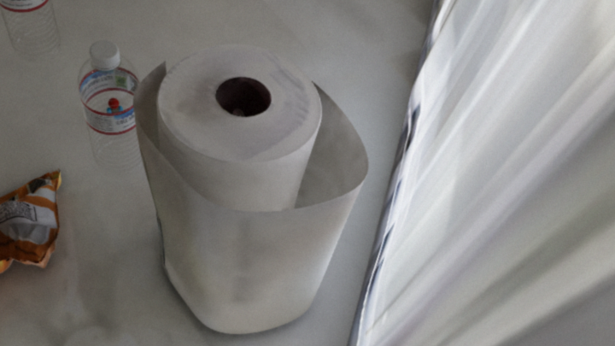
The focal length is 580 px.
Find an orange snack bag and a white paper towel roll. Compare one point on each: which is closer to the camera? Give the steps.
Orange snack bag: pixel (4, 225), depth ≈ 59.6 cm
White paper towel roll: pixel (268, 173), depth ≈ 42.7 cm
Comparison: 42.7 < 59.6
Closer to the camera: white paper towel roll
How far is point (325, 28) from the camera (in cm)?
91.7
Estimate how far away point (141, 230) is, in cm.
67.9
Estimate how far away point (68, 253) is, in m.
0.650
